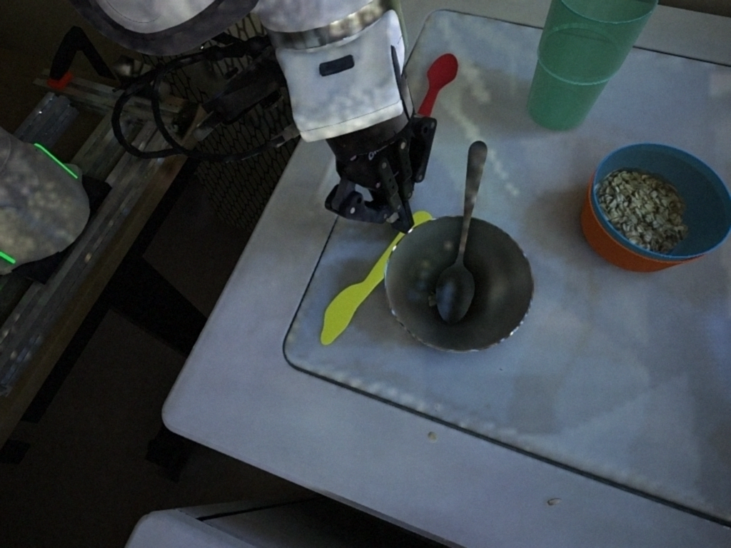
how far past the red spoon at x=441, y=74 is point x=133, y=144, depth-wise
=> About 17.3 cm
how far past point x=490, y=403 is point x=194, y=302, depth-wise
=> About 104.8 cm
The green plastic cup at x=562, y=74 is how far from the camera?
=> About 45.0 cm
how much further is point x=711, y=39 than the grey spoon at x=454, y=295 from the cam
=> About 13.9 cm
For the blue bowl at x=712, y=223 and point x=128, y=167, whose distance to the camera is larger?
=> Point x=128, y=167
Depth estimate for the orange bowl at x=636, y=261, please.
=> About 41.5 cm
Distance of point x=582, y=374 from the lens?
=> About 41.4 cm
